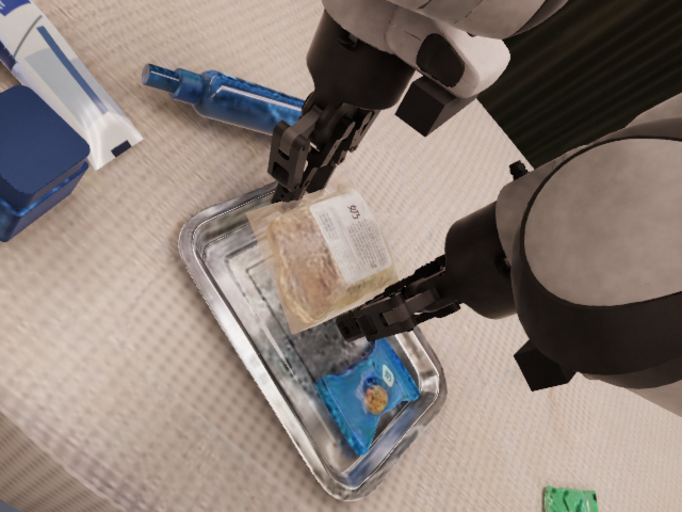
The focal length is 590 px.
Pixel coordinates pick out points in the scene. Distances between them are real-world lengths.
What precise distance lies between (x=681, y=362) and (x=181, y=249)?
0.343 meters

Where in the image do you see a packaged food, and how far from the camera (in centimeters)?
[341, 268], 46.6 centimeters

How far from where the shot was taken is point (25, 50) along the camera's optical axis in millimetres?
417

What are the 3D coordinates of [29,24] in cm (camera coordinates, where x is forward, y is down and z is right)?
(42.1, -16.4, -22.1)

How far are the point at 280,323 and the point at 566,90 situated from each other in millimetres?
907

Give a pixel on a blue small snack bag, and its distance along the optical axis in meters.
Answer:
(382, 389), 0.502 meters

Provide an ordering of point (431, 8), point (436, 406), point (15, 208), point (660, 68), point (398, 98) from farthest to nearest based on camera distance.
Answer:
point (660, 68), point (436, 406), point (398, 98), point (15, 208), point (431, 8)

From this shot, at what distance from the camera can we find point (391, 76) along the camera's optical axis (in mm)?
396

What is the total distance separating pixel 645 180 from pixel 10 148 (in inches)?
13.03

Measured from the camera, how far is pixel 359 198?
512mm

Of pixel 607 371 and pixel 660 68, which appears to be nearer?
pixel 607 371

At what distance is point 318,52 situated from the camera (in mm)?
402

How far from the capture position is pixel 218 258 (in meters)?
0.476

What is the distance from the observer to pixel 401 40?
1.189 ft

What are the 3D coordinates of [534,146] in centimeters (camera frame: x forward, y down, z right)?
(126.2, -23.2, 41.1)

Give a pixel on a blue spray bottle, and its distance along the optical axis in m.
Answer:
(214,94), 0.497 m

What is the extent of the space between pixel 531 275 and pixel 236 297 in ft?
0.975

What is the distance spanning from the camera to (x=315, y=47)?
0.405 m

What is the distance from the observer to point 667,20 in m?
1.014

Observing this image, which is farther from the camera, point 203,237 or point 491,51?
point 203,237
